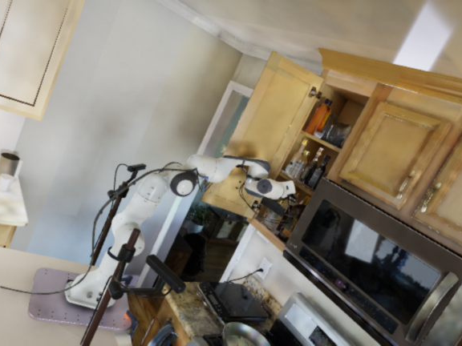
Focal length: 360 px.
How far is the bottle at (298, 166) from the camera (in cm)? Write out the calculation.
Physical size ≈ 15.9 cm
Endpoints: (293, 176), (307, 150)
Size in pixels = √((307 - 293)² + (176 - 150)²) = 30 px
Distance from the camera = focal length × physical size / size in pixels = 360 × 15.9 / 30 = 190.8 cm
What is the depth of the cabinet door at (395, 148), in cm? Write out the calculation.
Physical size ≈ 38.8 cm
Endpoints: (370, 193), (417, 110)
Size in pixels = √((417 - 370)² + (193 - 110)²) = 95 px
Distance from the camera = focal length × physical size / size in pixels = 360 × 38.8 / 95 = 147.0 cm
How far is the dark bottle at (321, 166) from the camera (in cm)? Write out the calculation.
Physical size ≈ 18.7 cm
Endpoints: (311, 187), (328, 155)
Size in pixels = √((328 - 311)² + (187 - 155)²) = 36 px
Distance from the camera = focal length × physical size / size in pixels = 360 × 18.7 / 36 = 187.0 cm
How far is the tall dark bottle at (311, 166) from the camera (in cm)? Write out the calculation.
Physical size ≈ 20.5 cm
Endpoints: (303, 182), (322, 148)
Size in pixels = √((322 - 303)² + (182 - 148)²) = 39 px
Distance from the camera = focal length × physical size / size in pixels = 360 × 20.5 / 39 = 189.2 cm
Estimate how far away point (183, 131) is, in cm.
300.9
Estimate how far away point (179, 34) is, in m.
2.640
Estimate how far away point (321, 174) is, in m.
1.865
